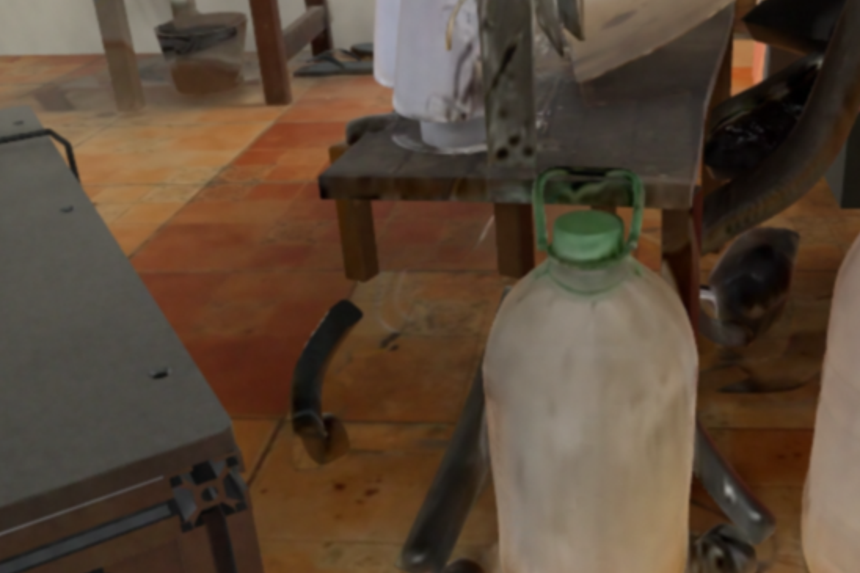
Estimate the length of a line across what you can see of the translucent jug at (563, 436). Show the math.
Real span ≈ 15.3 cm
Opposite edges: (488, 436), (693, 436)
Apparent span = 693 − 488 = 205 px
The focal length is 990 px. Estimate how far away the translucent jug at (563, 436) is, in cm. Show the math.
Distance from the camera = focal length × real span ÷ apparent span = 990 × 15.3 ÷ 205 = 73.9 cm
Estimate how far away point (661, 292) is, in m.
0.735
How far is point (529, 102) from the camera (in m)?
0.722
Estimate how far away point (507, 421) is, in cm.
72.8
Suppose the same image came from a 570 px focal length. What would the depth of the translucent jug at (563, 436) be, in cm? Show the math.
Distance from the camera = focal length × real span ÷ apparent span = 570 × 15.3 ÷ 205 = 42.5 cm
